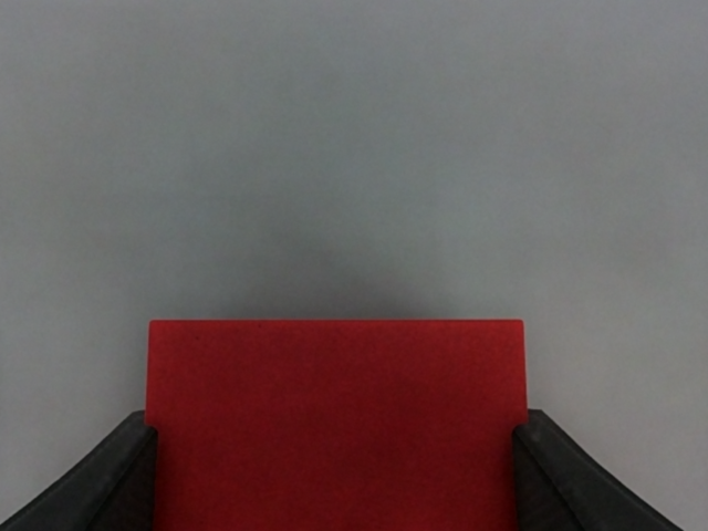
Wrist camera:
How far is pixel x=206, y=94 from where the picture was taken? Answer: That's 6.7 inches.
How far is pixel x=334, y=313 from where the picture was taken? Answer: That's 6.4 inches.
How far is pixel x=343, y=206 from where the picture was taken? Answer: That's 6.6 inches.
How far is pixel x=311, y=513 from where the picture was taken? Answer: That's 4.2 inches.
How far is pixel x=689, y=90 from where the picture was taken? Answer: That's 6.9 inches.
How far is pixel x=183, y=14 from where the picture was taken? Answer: That's 6.8 inches.
